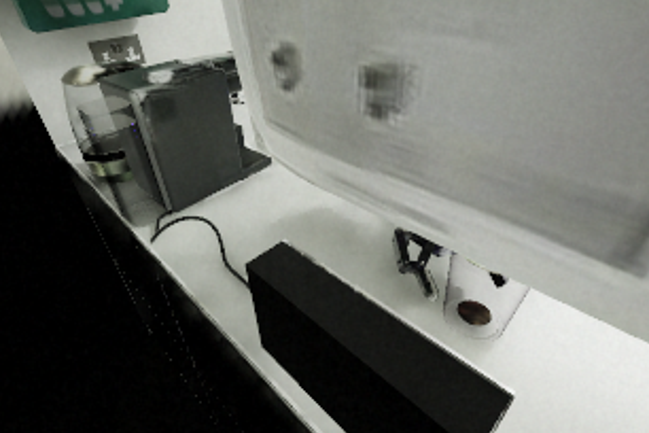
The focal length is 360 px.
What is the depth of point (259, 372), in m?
0.428
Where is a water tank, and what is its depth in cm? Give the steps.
Location: (113, 128)
Edge pixels: (100, 98), (145, 226)
Size in the image = √((145 - 100)² + (226 - 98)²) = 136 px
True size ≈ 23.8 cm
Depth = focal length · true size / size in the image = 360 · 23.8 / 136 = 63.0 cm
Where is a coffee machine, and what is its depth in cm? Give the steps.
Location: (198, 94)
Edge pixels: (162, 64), (225, 188)
Size in the image = √((225 - 162)² + (188 - 64)²) = 139 px
True size ≈ 26.5 cm
Depth = focal length · true size / size in the image = 360 · 26.5 / 139 = 68.6 cm
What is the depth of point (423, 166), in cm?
12.9
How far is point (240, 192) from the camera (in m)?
0.767
